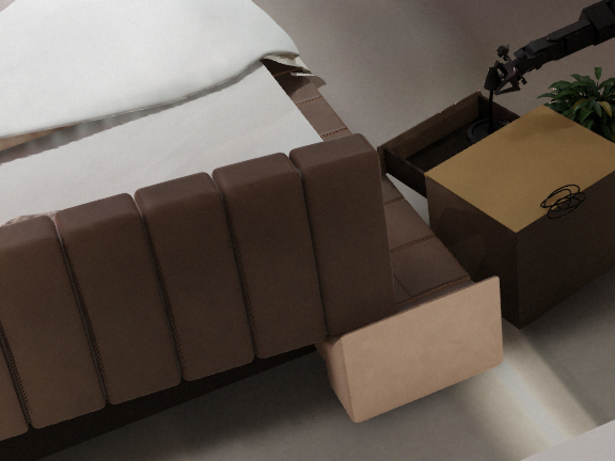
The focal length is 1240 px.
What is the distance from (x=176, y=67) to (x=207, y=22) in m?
0.303

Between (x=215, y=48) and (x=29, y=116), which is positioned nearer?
(x=29, y=116)

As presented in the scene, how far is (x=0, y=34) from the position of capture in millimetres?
4567

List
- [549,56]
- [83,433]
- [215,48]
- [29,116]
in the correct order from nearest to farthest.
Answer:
[83,433] → [549,56] → [29,116] → [215,48]

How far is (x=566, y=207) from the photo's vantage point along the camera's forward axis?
357.7cm

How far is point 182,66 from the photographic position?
14.120 feet

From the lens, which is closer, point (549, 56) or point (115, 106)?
point (549, 56)

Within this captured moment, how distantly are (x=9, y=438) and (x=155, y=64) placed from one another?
1.488m

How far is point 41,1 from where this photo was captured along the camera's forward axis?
4.770m

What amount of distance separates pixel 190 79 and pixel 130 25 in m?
0.478

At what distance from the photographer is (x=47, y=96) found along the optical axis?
4189 mm

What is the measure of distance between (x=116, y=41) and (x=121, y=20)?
0.487ft

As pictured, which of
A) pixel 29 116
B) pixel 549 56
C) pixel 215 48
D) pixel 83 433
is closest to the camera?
pixel 83 433

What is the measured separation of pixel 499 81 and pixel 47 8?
6.012ft

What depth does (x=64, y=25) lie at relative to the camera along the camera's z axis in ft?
15.102

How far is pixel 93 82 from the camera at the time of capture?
167.79 inches

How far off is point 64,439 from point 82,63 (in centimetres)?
145.6

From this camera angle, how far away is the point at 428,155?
13.487ft

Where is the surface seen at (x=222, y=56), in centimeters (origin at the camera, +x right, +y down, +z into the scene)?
(-29.4, -60.6, 432.5)

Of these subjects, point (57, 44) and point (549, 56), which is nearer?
point (549, 56)

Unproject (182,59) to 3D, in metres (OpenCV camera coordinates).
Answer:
(-0.437, -0.597, 4.343)

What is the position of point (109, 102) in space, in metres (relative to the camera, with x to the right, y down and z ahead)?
(-0.660, -0.425, 4.164)

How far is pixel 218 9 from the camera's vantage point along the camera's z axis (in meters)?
4.596
